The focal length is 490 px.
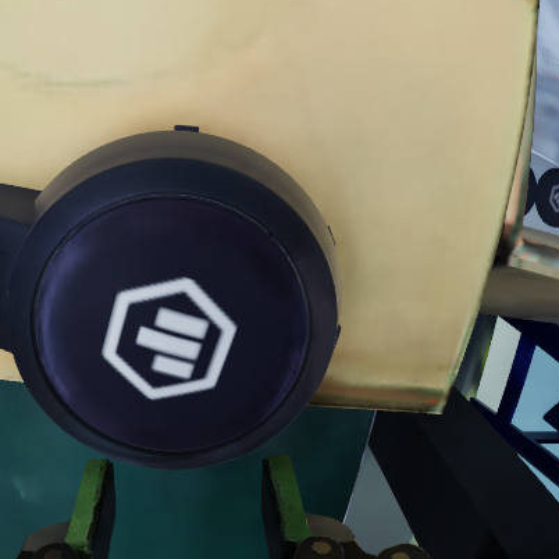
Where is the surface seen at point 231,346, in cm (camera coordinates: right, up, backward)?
(-1.1, -1.5, -11.0)

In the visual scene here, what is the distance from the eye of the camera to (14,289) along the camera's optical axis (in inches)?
4.02

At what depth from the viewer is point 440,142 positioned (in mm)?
140

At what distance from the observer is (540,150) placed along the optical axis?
1.331 feet

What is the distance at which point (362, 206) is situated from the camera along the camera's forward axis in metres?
0.141

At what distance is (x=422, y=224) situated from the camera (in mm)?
146

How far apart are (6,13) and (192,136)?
66 mm

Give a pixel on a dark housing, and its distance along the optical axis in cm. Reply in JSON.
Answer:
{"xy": [21, 242], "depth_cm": 10.3}

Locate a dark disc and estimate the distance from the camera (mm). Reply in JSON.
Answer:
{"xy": [552, 213], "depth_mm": 476}

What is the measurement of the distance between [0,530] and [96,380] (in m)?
0.255

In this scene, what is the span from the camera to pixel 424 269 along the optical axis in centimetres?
15.0

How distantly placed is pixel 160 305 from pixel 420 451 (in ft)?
2.133

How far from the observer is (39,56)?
0.372 ft

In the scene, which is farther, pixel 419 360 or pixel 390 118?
pixel 419 360

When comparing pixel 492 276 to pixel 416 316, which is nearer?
pixel 416 316

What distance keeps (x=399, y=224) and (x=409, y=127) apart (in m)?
0.029

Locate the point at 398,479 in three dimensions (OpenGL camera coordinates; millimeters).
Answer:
(195, -305, -716)

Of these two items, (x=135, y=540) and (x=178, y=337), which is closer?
(x=178, y=337)

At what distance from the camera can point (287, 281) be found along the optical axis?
4.33 inches
